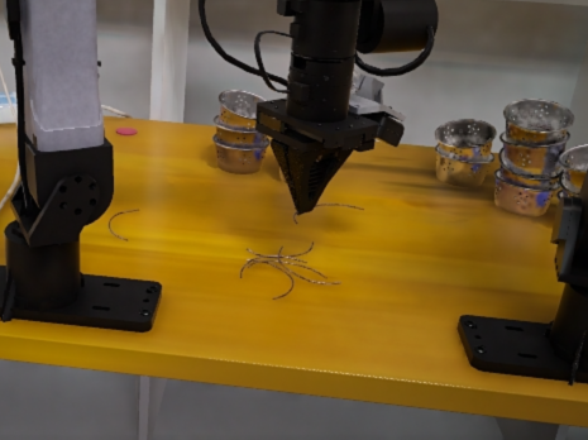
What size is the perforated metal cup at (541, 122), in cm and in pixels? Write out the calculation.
True size ≈ 7.4 cm
Edge pixels: (506, 122), (574, 122)
Apparent size = 574 - 506 = 68 px
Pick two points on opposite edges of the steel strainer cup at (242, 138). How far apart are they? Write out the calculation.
True size ≈ 6.2 cm
Edge pixels: (216, 128), (261, 146)
Apparent size = sqrt((261 - 216)^2 + (146 - 128)^2) = 48 px
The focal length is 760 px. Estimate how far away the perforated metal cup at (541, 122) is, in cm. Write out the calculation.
Distance from the camera = focal length * true size / apparent size = 760 * 7.4 / 68 = 82.7 cm
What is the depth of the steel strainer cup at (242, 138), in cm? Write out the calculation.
Distance from the camera = focal length * true size / apparent size = 760 * 6.2 / 48 = 98.2 cm
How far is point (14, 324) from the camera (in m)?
0.625
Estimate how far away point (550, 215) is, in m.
0.903
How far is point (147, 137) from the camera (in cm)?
107.6
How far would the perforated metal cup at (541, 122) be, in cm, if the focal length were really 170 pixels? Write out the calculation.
Distance from the camera = focal length * true size / apparent size = 170 * 7.4 / 68 = 18.5 cm
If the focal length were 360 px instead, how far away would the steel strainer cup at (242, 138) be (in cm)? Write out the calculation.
Distance from the camera = focal length * true size / apparent size = 360 * 6.2 / 48 = 46.5 cm
